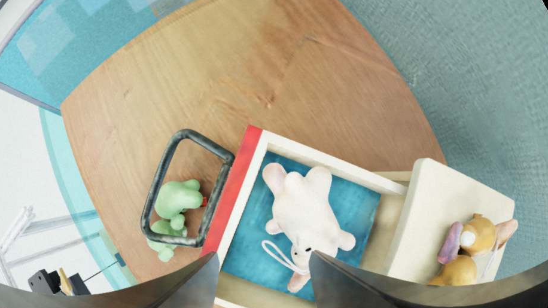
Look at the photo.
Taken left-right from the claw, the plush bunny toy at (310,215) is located 2.8 centimetres to the right.
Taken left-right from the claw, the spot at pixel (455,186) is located 13.0 centimetres to the right.
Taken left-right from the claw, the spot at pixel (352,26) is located 11.1 centimetres to the right.
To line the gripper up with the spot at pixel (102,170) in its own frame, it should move 18.0 centimetres to the left and 2.8 centimetres down.
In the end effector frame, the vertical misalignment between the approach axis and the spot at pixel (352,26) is 11.7 centimetres up.
